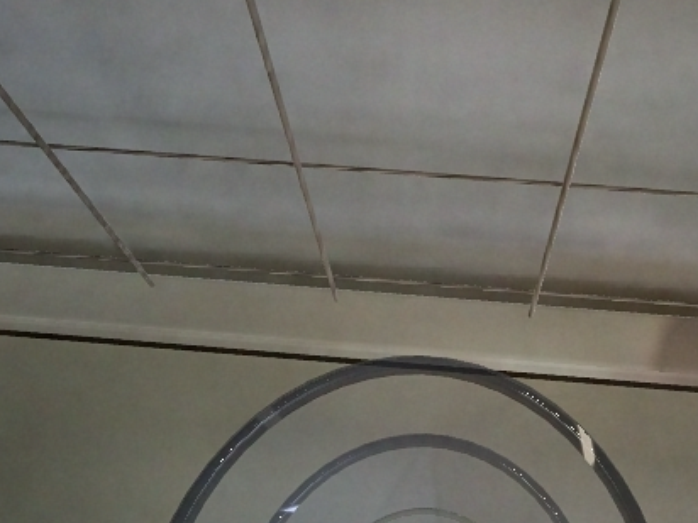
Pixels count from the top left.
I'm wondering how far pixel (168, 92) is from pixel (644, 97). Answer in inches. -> 5.8 in
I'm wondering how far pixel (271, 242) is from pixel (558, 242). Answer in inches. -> 4.8 in
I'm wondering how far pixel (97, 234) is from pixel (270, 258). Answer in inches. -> 3.0 in
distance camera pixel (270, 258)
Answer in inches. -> 12.1 in
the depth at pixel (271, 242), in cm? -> 29.4 cm
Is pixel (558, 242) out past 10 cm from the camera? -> yep
